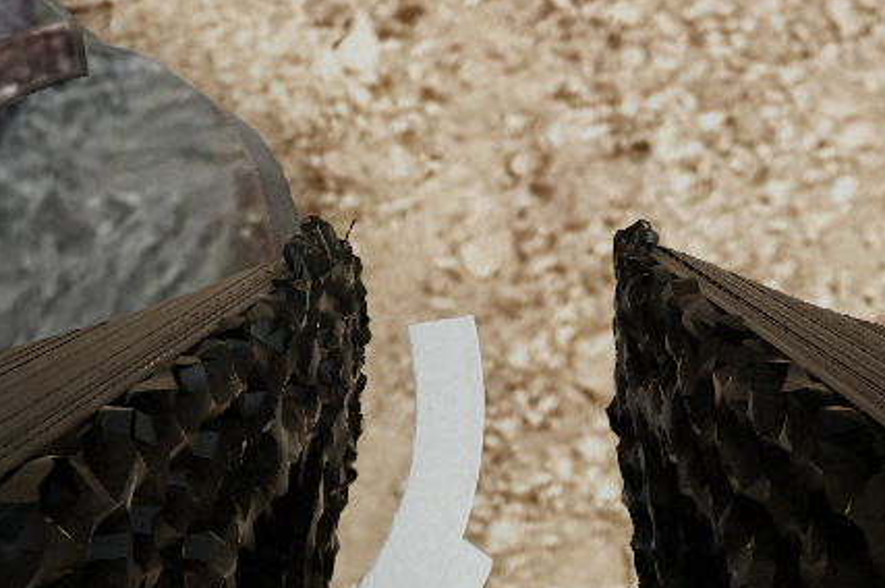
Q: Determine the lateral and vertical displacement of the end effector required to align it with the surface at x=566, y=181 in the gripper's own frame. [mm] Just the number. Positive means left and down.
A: -14, +23
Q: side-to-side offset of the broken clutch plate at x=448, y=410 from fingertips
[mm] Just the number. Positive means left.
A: +5
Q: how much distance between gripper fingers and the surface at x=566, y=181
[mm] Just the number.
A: 79
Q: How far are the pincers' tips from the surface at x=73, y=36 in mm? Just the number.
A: 91
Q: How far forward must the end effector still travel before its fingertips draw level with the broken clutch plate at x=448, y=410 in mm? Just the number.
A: 17
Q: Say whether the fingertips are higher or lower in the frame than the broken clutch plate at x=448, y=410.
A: higher
